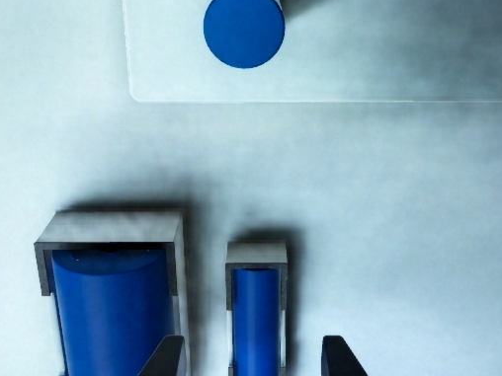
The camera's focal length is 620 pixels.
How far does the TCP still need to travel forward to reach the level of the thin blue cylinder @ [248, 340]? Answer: 0.038 m
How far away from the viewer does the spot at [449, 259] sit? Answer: 0.198 m
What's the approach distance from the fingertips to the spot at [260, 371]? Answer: 0.035 m
